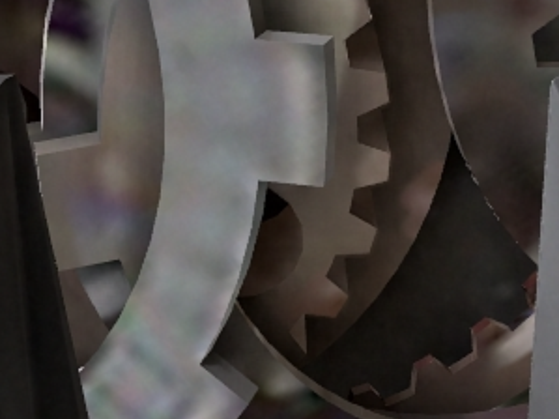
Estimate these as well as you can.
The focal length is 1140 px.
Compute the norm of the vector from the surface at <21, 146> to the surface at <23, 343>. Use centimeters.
1.1 cm
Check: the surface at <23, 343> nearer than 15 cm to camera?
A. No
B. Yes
B
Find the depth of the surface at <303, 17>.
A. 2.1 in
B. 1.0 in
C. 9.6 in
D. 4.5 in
D
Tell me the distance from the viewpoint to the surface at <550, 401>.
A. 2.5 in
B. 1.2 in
A
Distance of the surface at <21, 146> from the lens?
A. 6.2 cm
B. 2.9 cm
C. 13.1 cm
A
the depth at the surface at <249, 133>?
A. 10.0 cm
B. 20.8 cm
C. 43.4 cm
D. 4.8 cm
A
